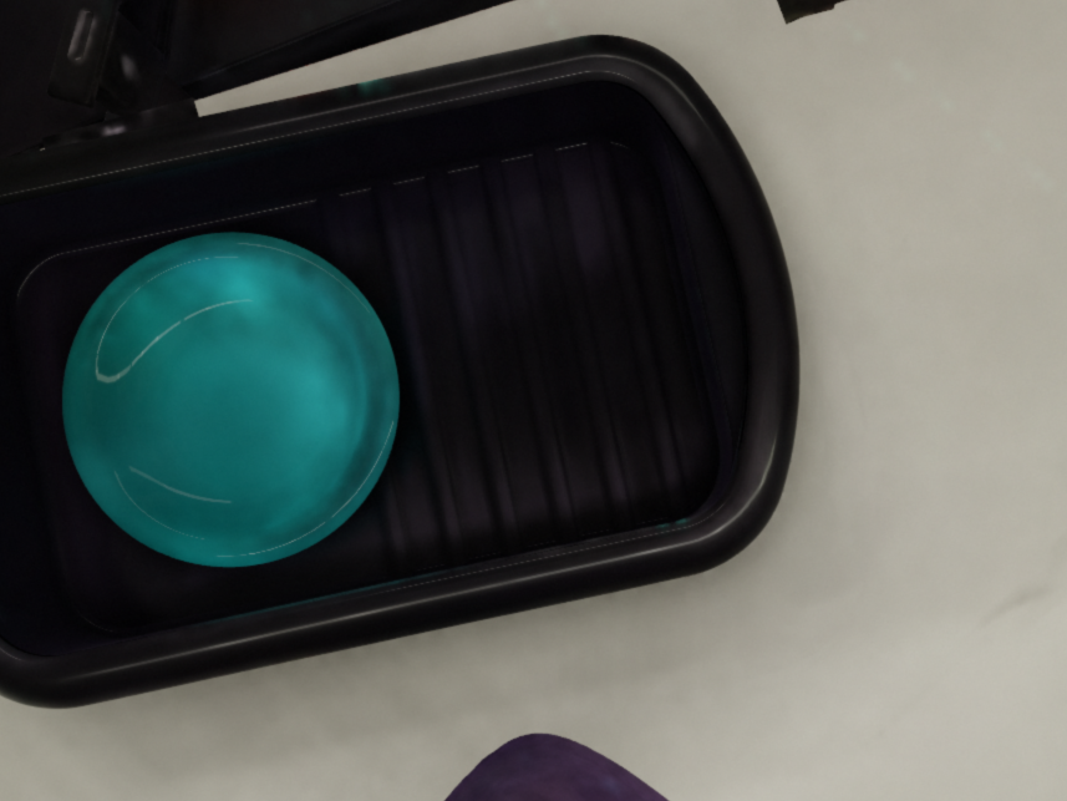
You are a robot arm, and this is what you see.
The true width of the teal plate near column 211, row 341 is 3.9in.
